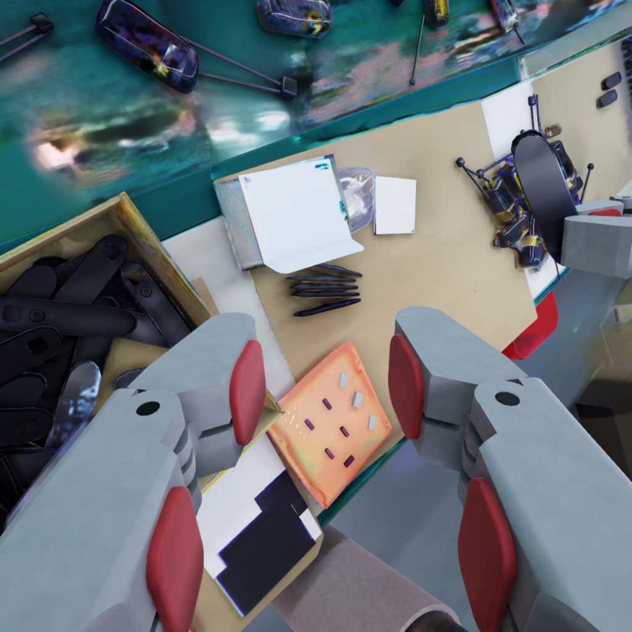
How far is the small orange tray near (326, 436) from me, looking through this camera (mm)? Roughly 509 mm
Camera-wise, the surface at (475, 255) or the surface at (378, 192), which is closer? The surface at (378, 192)
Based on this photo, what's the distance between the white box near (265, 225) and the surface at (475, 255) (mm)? Roughly 440 mm
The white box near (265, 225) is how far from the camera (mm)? Roughly 415 mm
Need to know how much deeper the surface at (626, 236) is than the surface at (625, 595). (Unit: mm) Roughly 197 mm
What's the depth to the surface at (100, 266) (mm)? Roughly 358 mm
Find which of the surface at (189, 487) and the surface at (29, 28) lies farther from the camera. The surface at (29, 28)
